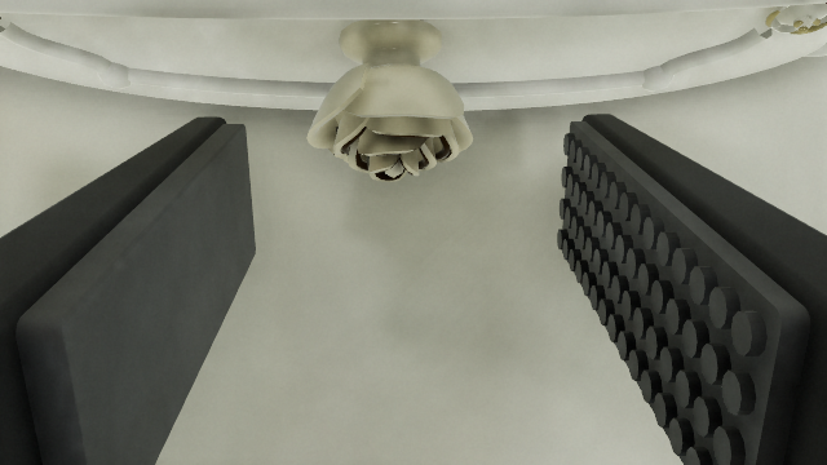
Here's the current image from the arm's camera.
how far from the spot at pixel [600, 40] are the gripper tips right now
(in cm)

4.1 centimetres

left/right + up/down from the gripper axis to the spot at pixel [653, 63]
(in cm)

4.5 centimetres to the right and 1.4 centimetres up

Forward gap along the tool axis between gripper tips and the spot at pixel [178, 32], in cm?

1.3 centimetres

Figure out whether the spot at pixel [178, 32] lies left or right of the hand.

Left

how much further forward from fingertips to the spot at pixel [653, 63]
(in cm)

2.7 centimetres

